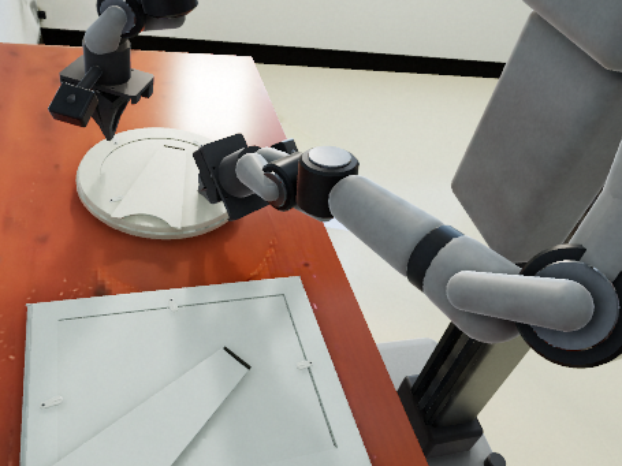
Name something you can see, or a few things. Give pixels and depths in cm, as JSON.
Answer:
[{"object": "beige round backing board", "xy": [164, 175], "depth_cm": 79.3}, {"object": "grey rectangular backing board", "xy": [122, 380], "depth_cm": 56.0}]

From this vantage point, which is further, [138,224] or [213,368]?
[138,224]

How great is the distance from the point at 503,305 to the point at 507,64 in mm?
393

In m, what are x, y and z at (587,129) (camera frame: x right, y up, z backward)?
(0.289, 0.109, -0.576)

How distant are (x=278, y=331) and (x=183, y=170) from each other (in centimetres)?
30.4

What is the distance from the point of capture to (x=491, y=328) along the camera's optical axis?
17.08 inches

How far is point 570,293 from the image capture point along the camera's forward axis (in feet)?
1.208

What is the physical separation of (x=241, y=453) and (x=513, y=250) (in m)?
0.408

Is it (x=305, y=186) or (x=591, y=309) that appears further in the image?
(x=305, y=186)

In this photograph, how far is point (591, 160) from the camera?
606 millimetres

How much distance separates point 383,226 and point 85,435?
335mm

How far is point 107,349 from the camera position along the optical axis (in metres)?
0.583

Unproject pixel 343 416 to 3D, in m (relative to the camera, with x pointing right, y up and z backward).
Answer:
(0.034, -0.191, -0.580)

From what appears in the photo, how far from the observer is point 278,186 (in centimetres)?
61.4

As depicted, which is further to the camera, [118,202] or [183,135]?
[183,135]

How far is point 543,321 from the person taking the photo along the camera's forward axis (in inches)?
14.97

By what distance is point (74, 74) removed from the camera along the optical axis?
0.712 metres

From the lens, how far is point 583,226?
1.312 feet
